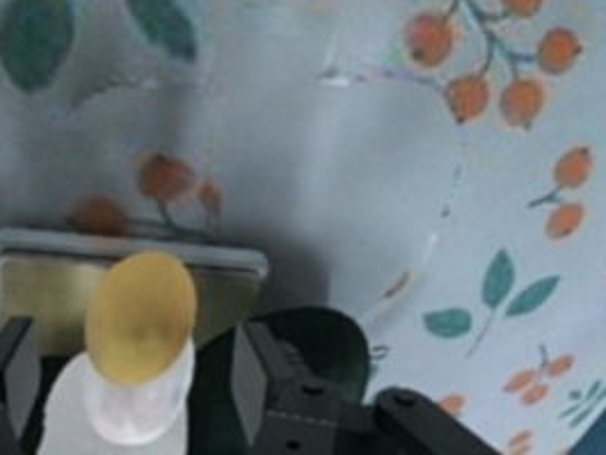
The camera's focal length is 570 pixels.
Of the spot at pixel (186, 10) and the spot at pixel (593, 110), the shallower in depth is the spot at pixel (186, 10).
Between the spot at pixel (165, 238) and the spot at pixel (85, 357), the one more in the foreground is the spot at pixel (85, 357).
Along the camera's viewing axis, the spot at pixel (284, 174) is 20.6 cm out.
From the lens, the spot at pixel (401, 353) is about 28.5 cm away.
